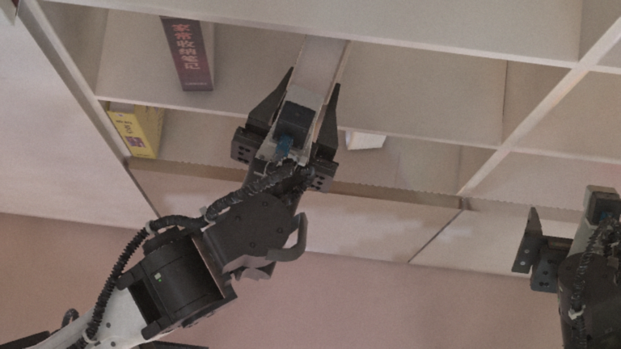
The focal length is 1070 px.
The estimated depth of the surface at 431,172 from the camera is 5.4 ft.
The surface at 491,145 is at a depth of 4.3 ft.
From the lens, the surface at 453,77 is about 4.4 ft away.
The scene depth at the surface at 285,113 is 3.0 ft.
